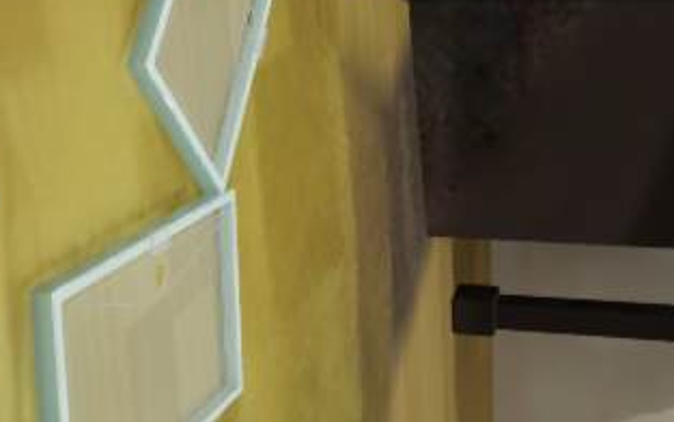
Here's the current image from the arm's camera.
How much greater is the camera distance to the point at x=586, y=280 than to the clear framed panel at x=117, y=412? Reply in plain English.
3.9 ft, approximately.
Depth estimate for the point at x=156, y=224, please. Reply in plain English.
About 2.3 ft from the camera.
Which of these two is further from the camera: the point at x=54, y=412, the point at x=653, y=358? Reply in plain English.
The point at x=653, y=358 lies farther out.
Depth to the point at x=171, y=138, please. Reply in plain English.
Depth: 2.3 ft.
Estimate the real-world distance between the point at x=586, y=280 and the clear framed panel at x=117, y=412. Reply in plain English.
They're about 4.2 ft apart.
How far away does the point at x=571, y=287 sit from the point where this was shot? Reply in plain English.
Its depth is about 6.0 ft.
Need depth of the point at x=524, y=414 from the camera. Reply in plain English.
6.3 ft or so.
